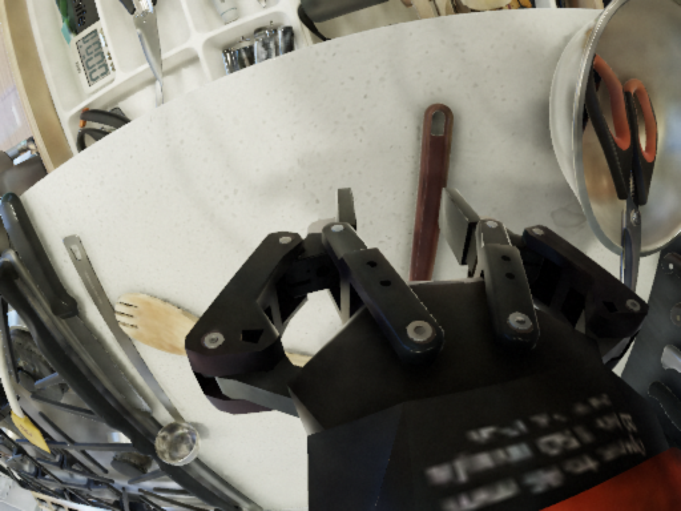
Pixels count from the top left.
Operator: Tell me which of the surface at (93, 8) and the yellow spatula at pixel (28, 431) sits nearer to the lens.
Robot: the surface at (93, 8)
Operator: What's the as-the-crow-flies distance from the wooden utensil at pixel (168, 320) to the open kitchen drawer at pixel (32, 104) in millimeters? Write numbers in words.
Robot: two hundred eighty-one millimetres
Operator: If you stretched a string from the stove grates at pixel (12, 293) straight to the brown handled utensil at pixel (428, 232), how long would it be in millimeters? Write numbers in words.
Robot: three hundred seventy-six millimetres
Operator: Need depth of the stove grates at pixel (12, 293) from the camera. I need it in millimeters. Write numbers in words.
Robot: two hundred fifteen millimetres
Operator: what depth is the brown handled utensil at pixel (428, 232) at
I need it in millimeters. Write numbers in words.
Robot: two hundred forty-eight millimetres
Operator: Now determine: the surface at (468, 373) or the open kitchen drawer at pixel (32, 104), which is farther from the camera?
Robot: the open kitchen drawer at pixel (32, 104)
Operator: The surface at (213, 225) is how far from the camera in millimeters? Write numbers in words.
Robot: two hundred forty-two millimetres
